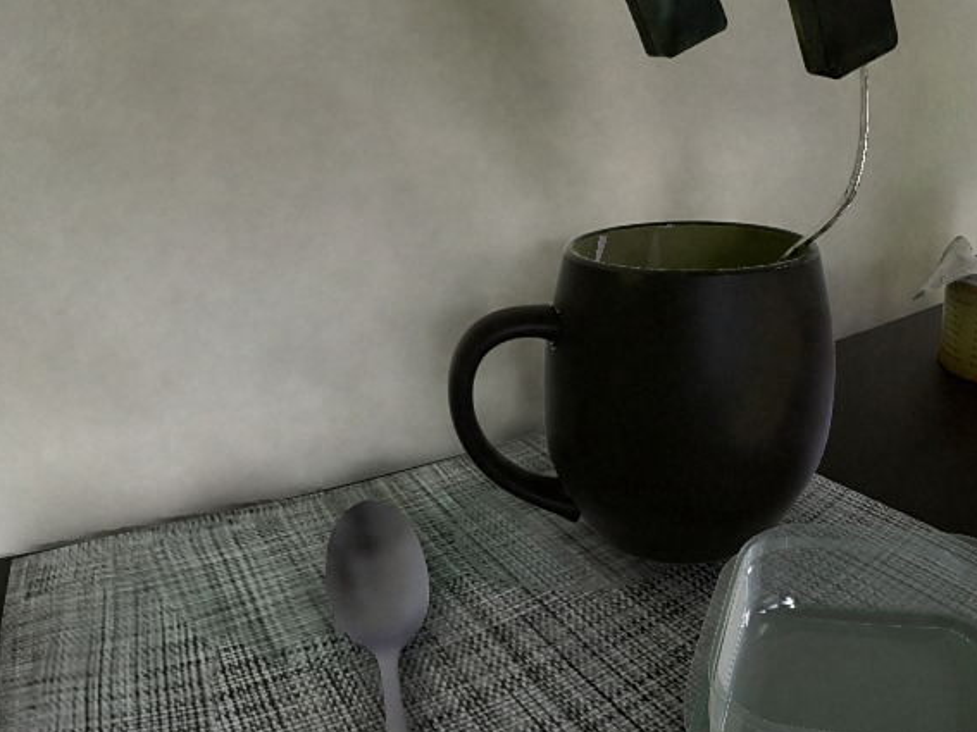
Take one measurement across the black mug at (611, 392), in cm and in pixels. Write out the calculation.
Actual span ≈ 12.7 cm
Edges: (448, 392), (833, 392)
Apparent span = 833 - 448 = 385 px
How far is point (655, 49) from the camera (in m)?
0.160
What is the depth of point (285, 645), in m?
0.213
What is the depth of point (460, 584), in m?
0.244
